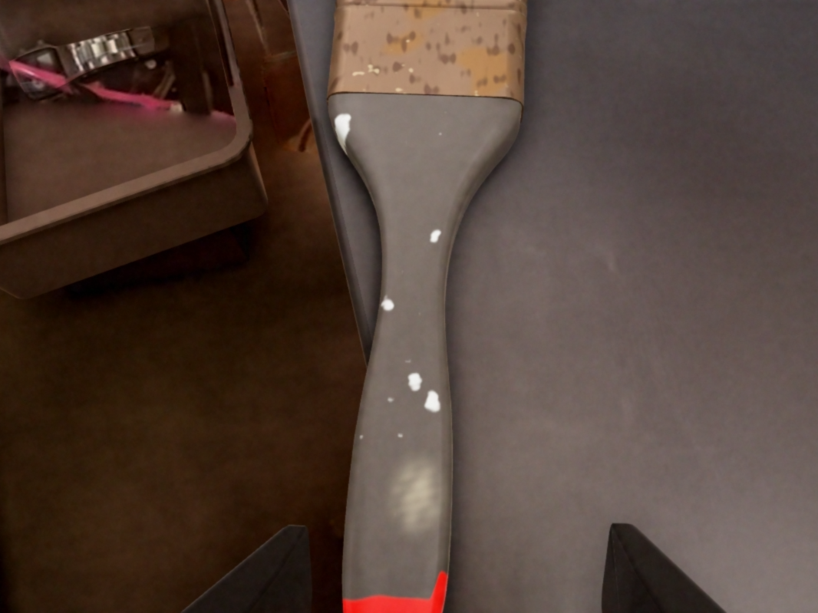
Question for the scene: gripper goes 5 cm ahead in its facing direction — is point 476,9 still beyond it? Yes or no?
yes
Question for the scene: gripper goes 8.7 cm ahead in its facing direction — is point 438,415 still beyond it? Yes or no?
no
Question for the scene: gripper goes 20 cm ahead in its facing direction — is point 239,100 still beyond it? Yes or no?
yes
pointing at point 476,9: required horizontal and vertical move
Answer in cm. Reply in plain English.
Approximately 0.1 cm to the right and 6.3 cm up.
From the wrist cam's point of view, where is point 438,415 relative to the gripper's aim, horizontally and vertically in cm? Reply in plain English.
Shift 0.4 cm to the left and 0.1 cm up.
How far sideways must you move the gripper to be aligned with point 239,100 in cm? Reply in plain English.
14.3 cm to the left, roughly.
